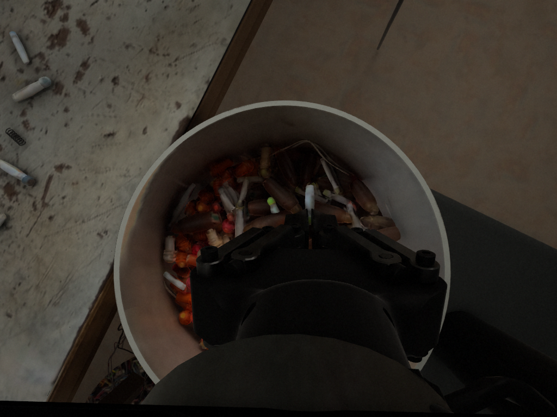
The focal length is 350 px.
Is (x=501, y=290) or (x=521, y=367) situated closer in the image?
(x=521, y=367)

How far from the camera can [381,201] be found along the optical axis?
0.27 meters

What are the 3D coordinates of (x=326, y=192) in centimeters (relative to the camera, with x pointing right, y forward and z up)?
(3.7, 26.7, 1.2)

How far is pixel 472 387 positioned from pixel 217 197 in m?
0.22

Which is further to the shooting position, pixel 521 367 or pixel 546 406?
pixel 521 367

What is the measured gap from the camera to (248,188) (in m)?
0.28

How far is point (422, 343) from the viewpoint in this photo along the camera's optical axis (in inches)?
4.73

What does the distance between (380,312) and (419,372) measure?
0.02 m

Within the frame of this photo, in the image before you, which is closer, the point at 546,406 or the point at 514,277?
the point at 546,406

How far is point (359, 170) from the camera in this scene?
26.2cm

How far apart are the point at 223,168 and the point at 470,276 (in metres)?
0.74

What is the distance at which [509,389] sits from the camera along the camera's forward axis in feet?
0.28

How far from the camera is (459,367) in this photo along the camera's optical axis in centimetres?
64.7

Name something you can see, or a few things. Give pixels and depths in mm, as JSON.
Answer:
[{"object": "whitish-grey cylinder", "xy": [237, 226], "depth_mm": 258}, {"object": "dark brown capsule", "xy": [290, 204], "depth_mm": 247}]

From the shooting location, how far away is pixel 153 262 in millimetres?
239

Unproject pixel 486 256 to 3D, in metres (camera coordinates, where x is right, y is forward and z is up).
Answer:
(0.470, 0.796, -0.109)

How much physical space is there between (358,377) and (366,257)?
9.1 centimetres

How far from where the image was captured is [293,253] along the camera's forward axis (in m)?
0.15
